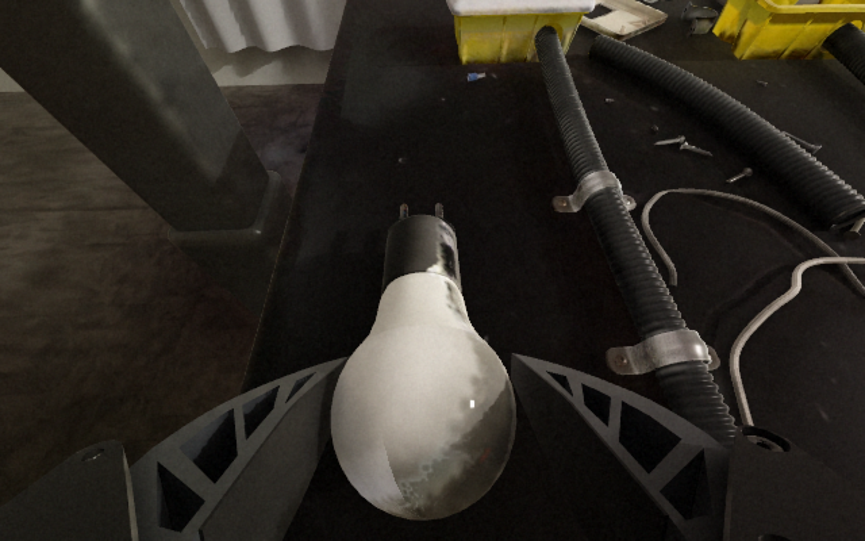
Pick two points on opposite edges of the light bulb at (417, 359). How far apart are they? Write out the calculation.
Real size ≈ 4.8 cm
Edges: (363, 341), (513, 391)
Size in the image = √((513 - 363)² + (391 - 341)²) = 158 px
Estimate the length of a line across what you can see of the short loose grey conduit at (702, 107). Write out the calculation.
Real size ≈ 22.2 cm
Edges: (599, 35), (860, 218)
Size in the image = √((860 - 599)² + (218 - 35)²) = 319 px
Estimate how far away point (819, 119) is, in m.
0.255
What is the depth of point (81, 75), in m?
0.244
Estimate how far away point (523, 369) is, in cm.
10.7
